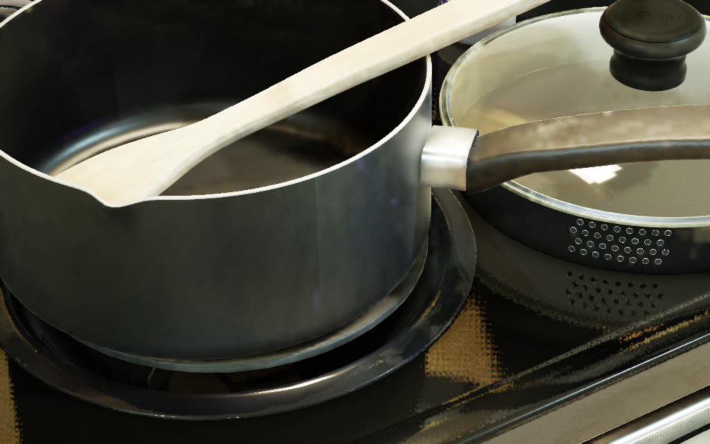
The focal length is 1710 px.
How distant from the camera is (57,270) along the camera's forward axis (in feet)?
2.333

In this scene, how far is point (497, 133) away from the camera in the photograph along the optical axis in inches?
29.34

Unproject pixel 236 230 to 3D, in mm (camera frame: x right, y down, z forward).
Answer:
(-48, 3, 683)

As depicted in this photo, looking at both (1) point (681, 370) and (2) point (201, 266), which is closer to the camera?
(2) point (201, 266)

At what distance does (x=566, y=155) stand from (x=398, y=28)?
10.5 cm

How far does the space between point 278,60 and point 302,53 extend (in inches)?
0.60

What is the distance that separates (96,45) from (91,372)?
163mm

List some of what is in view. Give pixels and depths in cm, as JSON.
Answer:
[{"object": "wooden spoon", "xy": [129, 171], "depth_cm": 77.7}]

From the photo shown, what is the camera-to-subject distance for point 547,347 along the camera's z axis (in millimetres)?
759

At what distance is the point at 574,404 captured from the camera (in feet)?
2.393

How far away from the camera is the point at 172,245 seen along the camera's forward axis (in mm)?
684

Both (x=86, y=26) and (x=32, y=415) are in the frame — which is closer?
(x=32, y=415)

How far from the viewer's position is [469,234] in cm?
82.3

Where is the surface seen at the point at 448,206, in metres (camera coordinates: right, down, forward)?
(0.046, -0.008, 0.839)

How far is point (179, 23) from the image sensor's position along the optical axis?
2.799 ft

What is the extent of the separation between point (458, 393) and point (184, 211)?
5.87 inches

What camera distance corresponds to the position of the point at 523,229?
81.7 cm

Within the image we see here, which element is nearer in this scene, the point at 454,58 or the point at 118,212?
the point at 118,212
